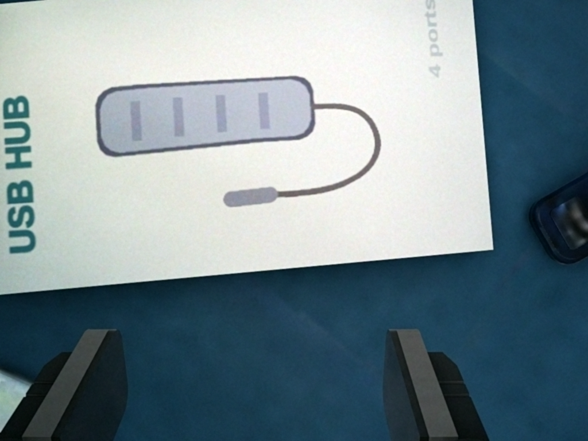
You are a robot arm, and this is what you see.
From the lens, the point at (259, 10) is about 9.3 in away.
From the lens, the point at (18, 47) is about 9.3 in away.
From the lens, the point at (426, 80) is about 9.3 in away.
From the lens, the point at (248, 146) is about 9.2 in away.
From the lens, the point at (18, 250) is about 9.1 in away.
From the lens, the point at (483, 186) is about 9.2 in away.
